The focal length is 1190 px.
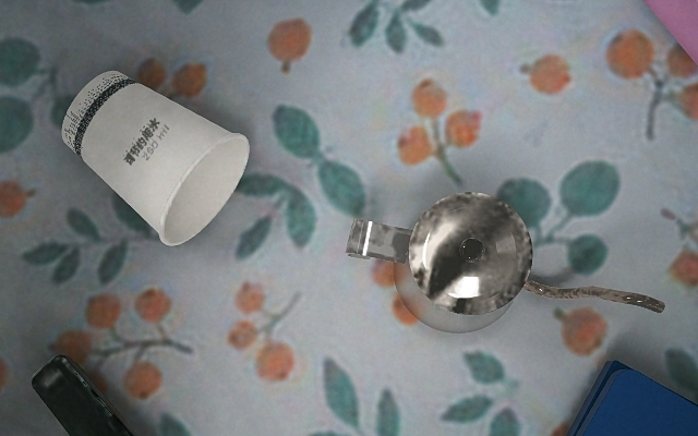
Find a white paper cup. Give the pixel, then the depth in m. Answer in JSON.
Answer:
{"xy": [139, 158], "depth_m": 0.646}

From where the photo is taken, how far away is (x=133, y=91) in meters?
0.668

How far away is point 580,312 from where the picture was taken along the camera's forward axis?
2.255 ft

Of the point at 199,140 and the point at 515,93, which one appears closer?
the point at 199,140

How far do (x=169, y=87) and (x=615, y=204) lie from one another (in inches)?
10.82

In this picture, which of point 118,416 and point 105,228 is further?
point 105,228

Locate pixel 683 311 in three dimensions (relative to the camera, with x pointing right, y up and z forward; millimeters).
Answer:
(193, -54, 685)

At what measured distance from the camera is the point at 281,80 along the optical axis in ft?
2.342

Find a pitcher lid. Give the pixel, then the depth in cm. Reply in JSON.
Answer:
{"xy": [470, 240], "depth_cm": 60.6}

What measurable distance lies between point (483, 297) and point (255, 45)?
21.8 centimetres

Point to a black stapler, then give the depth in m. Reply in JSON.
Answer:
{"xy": [81, 413], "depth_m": 0.659}

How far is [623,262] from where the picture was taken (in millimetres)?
690

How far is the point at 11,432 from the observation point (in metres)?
0.693

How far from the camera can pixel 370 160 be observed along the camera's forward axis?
705 millimetres

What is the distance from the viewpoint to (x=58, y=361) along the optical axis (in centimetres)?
66.6

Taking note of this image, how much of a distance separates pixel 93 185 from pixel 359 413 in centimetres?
20.9

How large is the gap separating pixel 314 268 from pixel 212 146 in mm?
104

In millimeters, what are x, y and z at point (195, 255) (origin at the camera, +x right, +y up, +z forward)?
(-91, -22, 702)

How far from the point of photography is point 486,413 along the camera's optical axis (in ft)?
2.238
